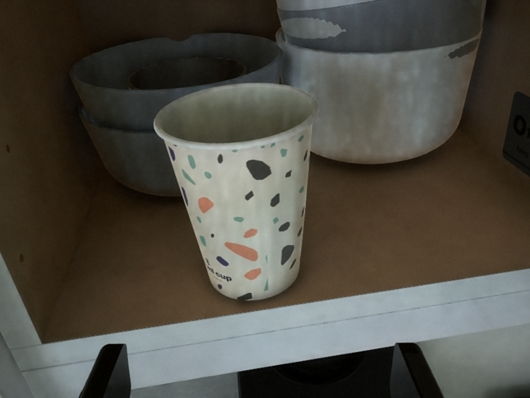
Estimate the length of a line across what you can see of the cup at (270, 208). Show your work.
True size ≈ 12.7 cm
Edge pixels: (224, 85), (296, 278)
Size in pixels = √((296 - 224)² + (278 - 85)²) = 206 px
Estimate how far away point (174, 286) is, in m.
0.305
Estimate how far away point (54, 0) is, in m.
0.381
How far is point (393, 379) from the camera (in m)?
0.159
